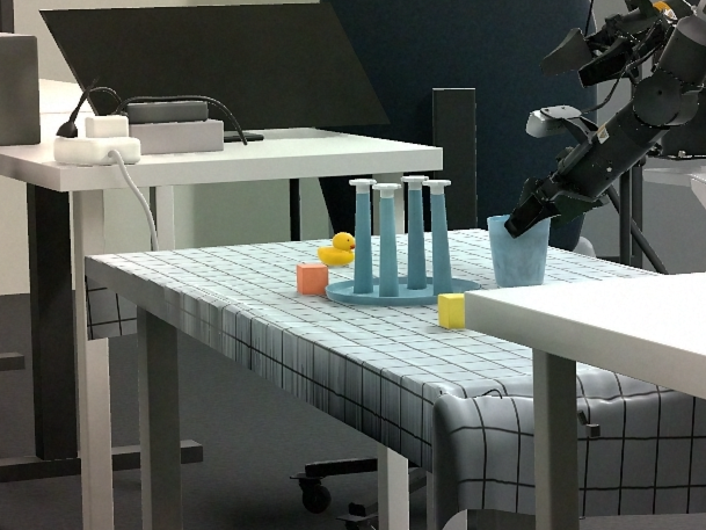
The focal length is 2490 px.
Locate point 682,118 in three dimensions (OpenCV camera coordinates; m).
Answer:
(0.378, -0.168, 2.861)

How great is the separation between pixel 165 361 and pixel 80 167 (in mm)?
356

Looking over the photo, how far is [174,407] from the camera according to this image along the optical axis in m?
3.35

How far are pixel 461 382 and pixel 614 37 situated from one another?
92.7cm

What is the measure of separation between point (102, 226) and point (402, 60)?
72.6cm

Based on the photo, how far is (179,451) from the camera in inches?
132.32

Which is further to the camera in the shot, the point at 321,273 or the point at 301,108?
the point at 301,108

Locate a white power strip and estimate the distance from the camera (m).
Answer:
[68,142], 3.581 m

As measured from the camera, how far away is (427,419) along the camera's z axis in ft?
7.64

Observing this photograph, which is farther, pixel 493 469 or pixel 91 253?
pixel 91 253

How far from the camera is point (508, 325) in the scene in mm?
2150

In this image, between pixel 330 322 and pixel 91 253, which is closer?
pixel 330 322

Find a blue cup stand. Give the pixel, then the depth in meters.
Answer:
(384, 287), 2.869 meters

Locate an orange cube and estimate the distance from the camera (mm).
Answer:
(319, 277), 2949 mm

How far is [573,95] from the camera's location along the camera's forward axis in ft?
13.59

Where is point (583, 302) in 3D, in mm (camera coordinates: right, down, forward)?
(199, 32, 2144)

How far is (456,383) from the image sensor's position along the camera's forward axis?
2330mm

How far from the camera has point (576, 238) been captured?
422.3 cm

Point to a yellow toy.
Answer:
(328, 255)

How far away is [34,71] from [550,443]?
6.356ft

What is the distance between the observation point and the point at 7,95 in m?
3.93
